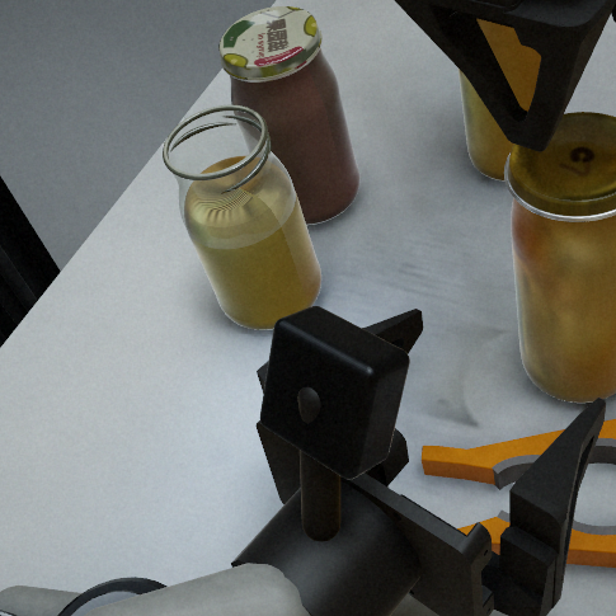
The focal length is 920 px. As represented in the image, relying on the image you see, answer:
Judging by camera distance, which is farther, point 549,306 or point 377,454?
point 549,306

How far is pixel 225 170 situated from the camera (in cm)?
44.4

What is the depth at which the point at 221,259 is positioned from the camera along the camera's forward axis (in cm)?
48.6

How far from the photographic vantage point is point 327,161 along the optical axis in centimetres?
54.4

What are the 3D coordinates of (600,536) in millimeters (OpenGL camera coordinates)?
(125, -98, -402)

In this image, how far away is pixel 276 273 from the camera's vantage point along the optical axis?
19.58 inches

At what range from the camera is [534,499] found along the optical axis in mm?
324

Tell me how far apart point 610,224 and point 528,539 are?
0.413ft

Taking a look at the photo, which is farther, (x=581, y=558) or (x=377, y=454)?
(x=581, y=558)

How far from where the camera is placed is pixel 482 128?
0.540 m

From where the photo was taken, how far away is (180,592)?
0.318 m

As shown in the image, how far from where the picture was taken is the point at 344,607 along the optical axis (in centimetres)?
32.5

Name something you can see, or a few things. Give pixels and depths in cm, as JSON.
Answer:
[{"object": "small glass jar", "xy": [234, 158], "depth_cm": 49.9}]

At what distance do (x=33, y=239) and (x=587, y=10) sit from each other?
68.4 cm

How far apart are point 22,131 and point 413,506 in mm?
1873

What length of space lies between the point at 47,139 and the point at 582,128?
176.0 centimetres

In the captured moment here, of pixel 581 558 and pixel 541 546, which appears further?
pixel 581 558

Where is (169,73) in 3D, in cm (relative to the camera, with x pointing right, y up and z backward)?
(-30.8, 52.3, -203.7)
